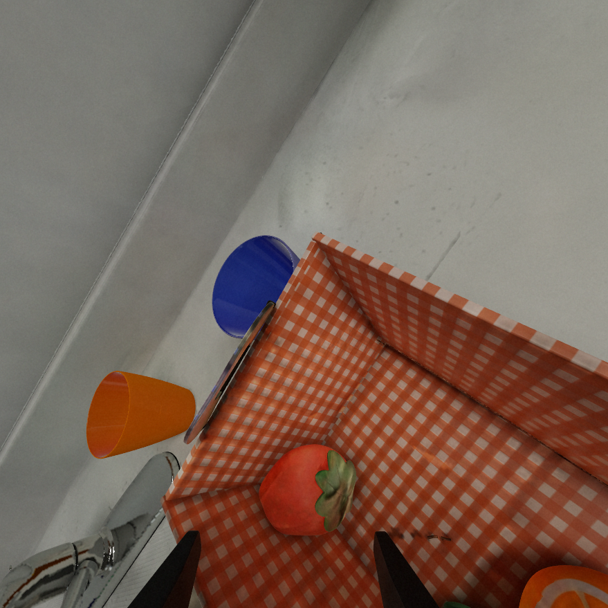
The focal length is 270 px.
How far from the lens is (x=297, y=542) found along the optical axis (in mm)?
158

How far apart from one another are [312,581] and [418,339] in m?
0.15

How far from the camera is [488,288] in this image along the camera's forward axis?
0.18 metres

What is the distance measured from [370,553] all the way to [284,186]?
1.136 feet

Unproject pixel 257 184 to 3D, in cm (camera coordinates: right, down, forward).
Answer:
(-6.1, -15.4, 35.6)

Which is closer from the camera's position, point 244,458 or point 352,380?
point 244,458

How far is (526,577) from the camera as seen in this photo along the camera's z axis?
131 millimetres

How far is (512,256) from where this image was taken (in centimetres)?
18.3

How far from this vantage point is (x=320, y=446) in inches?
6.49

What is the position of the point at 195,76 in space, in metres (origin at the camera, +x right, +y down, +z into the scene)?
(-0.110, -0.227, 0.277)

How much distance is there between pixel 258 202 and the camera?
344 millimetres

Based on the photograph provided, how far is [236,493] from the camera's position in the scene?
0.17 meters

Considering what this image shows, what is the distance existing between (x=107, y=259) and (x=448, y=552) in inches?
15.21

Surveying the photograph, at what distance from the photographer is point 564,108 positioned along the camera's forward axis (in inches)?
7.69

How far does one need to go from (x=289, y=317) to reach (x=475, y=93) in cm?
24.8

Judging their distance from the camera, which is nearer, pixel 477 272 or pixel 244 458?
pixel 244 458

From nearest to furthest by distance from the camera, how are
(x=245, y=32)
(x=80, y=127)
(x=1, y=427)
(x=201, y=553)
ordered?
(x=201, y=553) → (x=80, y=127) → (x=245, y=32) → (x=1, y=427)

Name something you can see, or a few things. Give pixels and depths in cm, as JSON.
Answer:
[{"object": "orange cup", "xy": [121, 411], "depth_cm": 28.0}, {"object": "red-orange toy fruit", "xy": [309, 480], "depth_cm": 15.0}]
